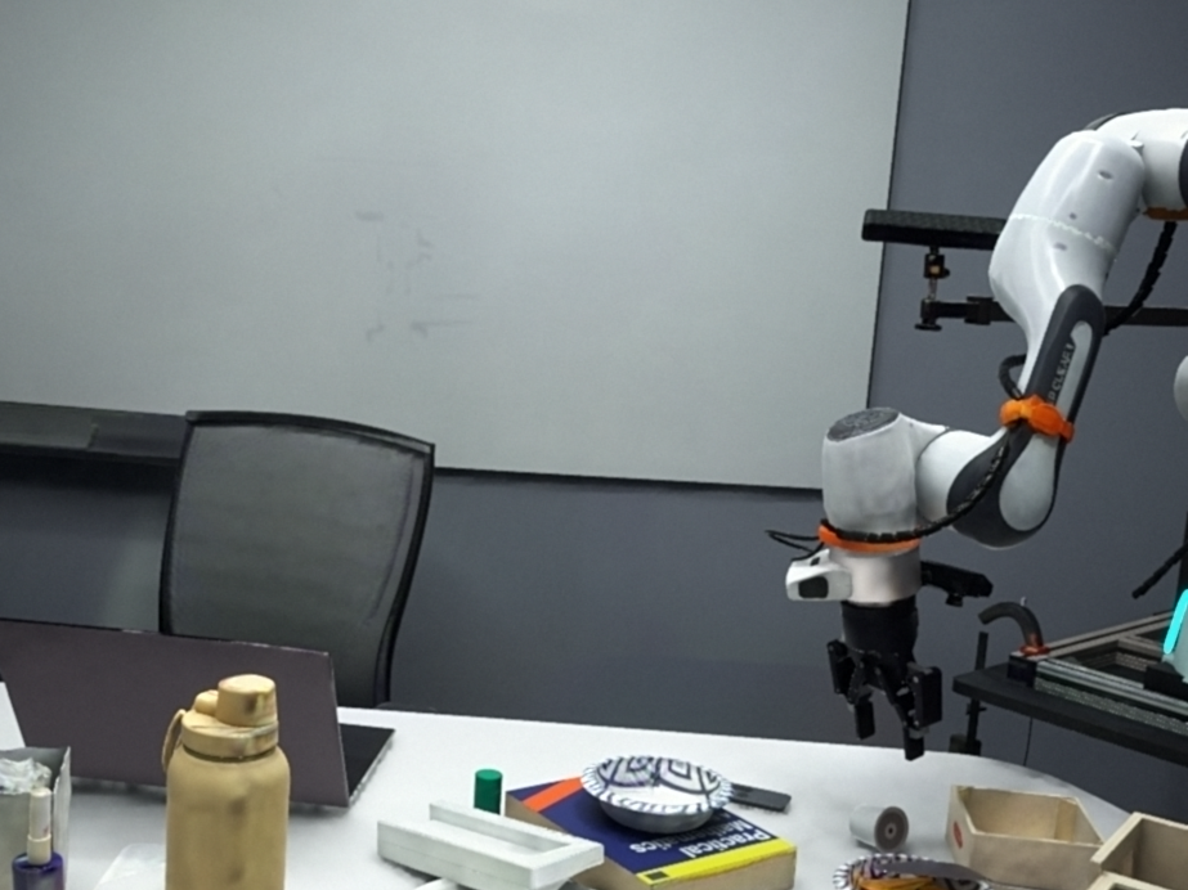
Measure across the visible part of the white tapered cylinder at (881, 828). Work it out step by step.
Real size ≈ 6.0 cm
Edge pixels: (849, 826), (908, 831)
Size in the image = sqrt((908 - 849)^2 + (831 - 826)^2) = 59 px
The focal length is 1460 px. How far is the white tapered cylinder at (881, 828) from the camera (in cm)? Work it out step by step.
Distance = focal length * real size / size in the image = 1460 * 6.0 / 59 = 148.5 cm
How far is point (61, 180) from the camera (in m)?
2.734
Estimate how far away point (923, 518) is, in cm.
144.4
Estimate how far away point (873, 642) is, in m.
1.443
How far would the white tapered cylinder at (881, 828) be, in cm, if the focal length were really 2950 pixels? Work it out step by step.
Distance = focal length * real size / size in the image = 2950 * 6.0 / 59 = 300.0 cm
